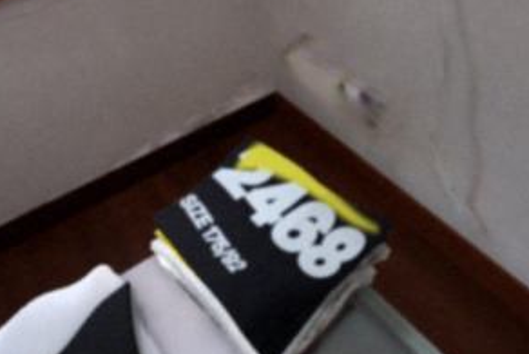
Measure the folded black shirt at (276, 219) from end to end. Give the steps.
Real size ≈ 13.4 cm
Edges: (211, 292), (314, 178)
Apparent size = √((314 − 211)² + (292 − 178)²) = 154 px
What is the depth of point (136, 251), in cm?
132.5
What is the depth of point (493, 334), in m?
1.04
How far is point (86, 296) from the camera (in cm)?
41.4
